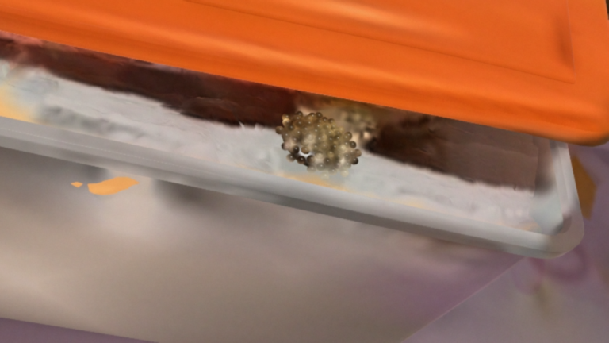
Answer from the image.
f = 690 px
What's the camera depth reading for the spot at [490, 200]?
48.1 cm.
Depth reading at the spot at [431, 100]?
45.2 cm.
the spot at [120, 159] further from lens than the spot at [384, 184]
Nope.
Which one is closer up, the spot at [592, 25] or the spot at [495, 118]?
The spot at [495, 118].
